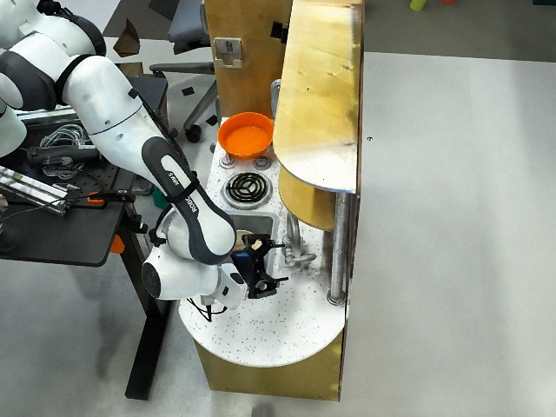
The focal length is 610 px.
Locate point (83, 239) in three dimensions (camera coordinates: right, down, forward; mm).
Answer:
(-419, 67, 1310)

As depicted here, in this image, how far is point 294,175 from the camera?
1103mm

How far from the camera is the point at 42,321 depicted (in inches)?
81.02

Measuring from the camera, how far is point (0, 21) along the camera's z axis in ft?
3.293

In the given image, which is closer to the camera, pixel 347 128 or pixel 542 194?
pixel 347 128

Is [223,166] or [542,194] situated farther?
[542,194]

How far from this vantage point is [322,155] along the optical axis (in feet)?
3.695

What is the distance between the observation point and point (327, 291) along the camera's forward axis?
1430mm

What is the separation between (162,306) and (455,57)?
1781mm

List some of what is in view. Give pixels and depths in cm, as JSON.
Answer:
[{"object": "tap spout", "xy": [296, 242], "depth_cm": 131.7}, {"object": "orange bowl", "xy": [234, 133], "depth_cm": 174.4}, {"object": "grey cables", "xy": [62, 132], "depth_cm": 146.5}, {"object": "black cylinder", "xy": [35, 156], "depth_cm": 138.4}]

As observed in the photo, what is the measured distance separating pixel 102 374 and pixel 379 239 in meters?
1.052

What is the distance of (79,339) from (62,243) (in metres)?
0.813

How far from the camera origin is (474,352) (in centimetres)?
192.4

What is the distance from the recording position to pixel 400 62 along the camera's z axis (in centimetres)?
282.8

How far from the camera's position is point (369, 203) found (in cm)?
231.4

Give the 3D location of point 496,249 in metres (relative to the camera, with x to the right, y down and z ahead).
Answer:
(0.769, 0.145, 2.160)

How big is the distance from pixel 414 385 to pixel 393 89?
1368 mm

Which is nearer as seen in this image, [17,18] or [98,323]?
[17,18]
